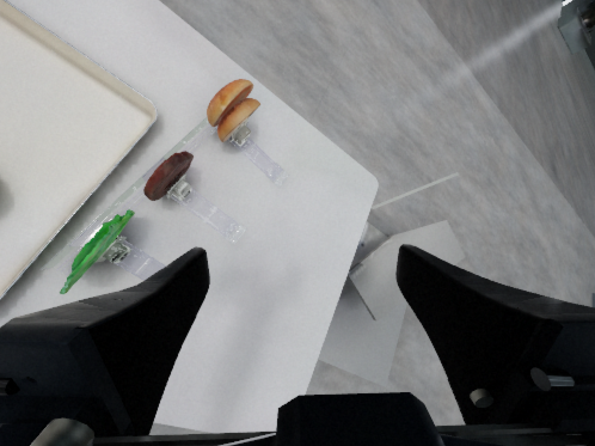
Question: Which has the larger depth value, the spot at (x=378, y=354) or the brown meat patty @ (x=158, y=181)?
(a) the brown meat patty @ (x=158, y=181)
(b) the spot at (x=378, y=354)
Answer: b

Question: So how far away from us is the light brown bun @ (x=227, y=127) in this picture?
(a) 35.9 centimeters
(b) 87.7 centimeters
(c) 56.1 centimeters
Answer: a

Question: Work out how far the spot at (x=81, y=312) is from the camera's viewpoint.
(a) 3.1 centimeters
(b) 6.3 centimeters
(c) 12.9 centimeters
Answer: b

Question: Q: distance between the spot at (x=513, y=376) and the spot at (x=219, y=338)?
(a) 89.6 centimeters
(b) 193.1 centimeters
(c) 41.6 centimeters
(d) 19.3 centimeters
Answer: c

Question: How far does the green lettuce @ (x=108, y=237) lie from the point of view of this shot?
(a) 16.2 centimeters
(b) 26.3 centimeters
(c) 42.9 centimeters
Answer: b

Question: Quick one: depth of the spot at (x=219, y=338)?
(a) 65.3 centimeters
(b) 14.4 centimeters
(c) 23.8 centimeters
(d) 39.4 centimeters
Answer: d

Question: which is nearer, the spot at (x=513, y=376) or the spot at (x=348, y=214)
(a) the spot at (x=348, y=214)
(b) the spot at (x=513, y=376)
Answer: b

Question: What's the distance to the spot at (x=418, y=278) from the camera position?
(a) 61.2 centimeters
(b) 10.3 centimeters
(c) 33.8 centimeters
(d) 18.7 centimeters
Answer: b

